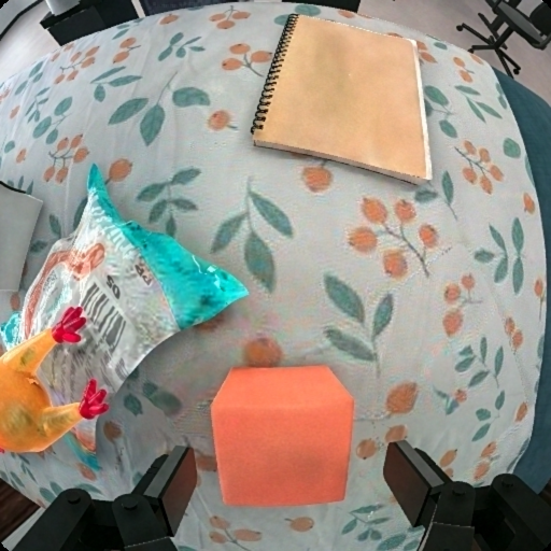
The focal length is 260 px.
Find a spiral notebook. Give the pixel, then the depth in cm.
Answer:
(320,68), 19.0 cm

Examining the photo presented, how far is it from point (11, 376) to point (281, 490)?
7.56 inches

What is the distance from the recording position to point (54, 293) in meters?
0.144

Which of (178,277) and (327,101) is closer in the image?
(178,277)

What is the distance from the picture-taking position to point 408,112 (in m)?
0.189

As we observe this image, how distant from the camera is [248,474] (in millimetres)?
112

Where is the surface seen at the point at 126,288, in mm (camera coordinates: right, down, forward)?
(-93, 8, 146)

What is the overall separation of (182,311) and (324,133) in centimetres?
16.8

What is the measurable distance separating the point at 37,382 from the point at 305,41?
0.384 m

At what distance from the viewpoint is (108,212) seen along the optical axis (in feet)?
0.542

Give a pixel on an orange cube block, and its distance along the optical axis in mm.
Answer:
(283,452), 113 mm

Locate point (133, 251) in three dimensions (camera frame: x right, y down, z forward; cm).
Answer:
(-9.0, -1.5, 15.1)

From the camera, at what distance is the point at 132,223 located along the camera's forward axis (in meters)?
0.159

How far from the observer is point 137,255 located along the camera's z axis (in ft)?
0.493

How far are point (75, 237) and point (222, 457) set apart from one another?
188 mm

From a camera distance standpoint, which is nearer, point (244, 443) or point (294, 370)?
point (244, 443)

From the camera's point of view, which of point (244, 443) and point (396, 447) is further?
point (244, 443)

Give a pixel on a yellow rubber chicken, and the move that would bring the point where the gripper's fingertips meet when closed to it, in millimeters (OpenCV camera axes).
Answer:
(25, 422), offset (-174, 15, 1)

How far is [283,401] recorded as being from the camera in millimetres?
119

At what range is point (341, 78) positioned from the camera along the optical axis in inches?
7.57
